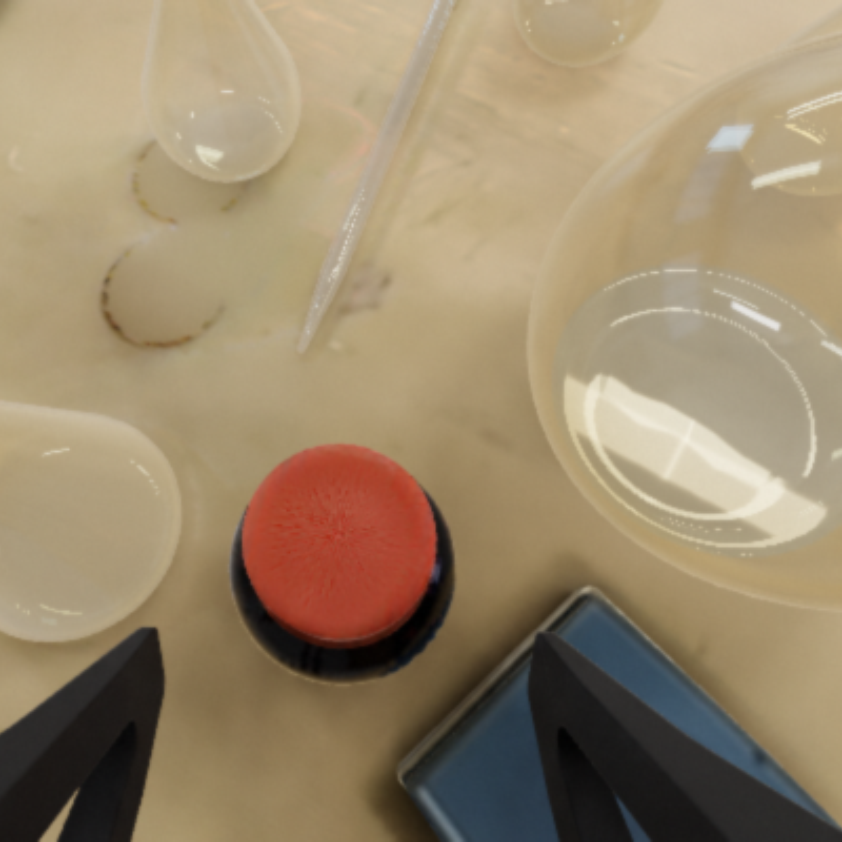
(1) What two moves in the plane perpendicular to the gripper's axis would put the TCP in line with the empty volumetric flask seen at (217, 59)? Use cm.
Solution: Left by 4.0 cm, up by 10.7 cm
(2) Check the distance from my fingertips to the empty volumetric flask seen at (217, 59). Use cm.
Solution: Roughly 17.7 cm
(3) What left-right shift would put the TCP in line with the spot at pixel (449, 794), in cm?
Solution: Right by 2.6 cm
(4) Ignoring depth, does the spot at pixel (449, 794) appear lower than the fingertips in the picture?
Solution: Yes
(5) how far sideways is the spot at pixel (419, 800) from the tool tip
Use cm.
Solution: Right by 1.9 cm
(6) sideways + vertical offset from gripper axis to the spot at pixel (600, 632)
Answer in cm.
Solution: Right by 6.8 cm, down by 3.5 cm
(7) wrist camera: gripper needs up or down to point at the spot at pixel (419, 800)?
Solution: Down
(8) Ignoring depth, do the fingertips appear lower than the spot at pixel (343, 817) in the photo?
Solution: No
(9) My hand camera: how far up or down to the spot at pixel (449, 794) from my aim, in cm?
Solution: Down by 6.3 cm
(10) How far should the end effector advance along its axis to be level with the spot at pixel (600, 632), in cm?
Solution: Roughly 4.4 cm
